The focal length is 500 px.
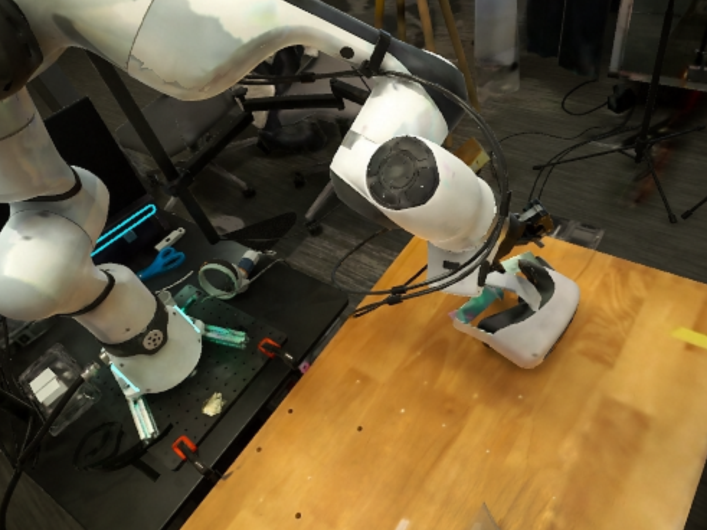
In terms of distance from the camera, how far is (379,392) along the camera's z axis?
86.7 centimetres

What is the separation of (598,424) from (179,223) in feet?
3.45

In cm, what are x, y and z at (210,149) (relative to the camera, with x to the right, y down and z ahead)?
(-31.9, -26.0, 113.3)

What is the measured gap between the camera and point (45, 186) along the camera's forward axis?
2.038 ft

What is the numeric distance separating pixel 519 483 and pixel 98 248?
98.7cm

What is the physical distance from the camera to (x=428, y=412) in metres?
0.82

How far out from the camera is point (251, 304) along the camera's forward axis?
1.07 m

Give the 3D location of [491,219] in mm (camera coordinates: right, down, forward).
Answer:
(146, -48, 528)

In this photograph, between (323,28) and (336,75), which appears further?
(336,75)

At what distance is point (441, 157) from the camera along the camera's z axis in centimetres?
44.9

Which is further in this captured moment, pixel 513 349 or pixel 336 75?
pixel 513 349

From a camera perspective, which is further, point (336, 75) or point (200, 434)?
point (200, 434)

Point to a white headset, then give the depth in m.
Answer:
(540, 317), 0.787 m

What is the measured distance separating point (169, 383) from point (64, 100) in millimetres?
1594

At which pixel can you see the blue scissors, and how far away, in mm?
(160, 261), 1213 mm

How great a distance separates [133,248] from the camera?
1.26 metres

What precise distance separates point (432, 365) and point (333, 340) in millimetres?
198

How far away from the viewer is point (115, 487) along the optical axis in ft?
2.84

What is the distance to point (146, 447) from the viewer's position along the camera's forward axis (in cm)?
88.1
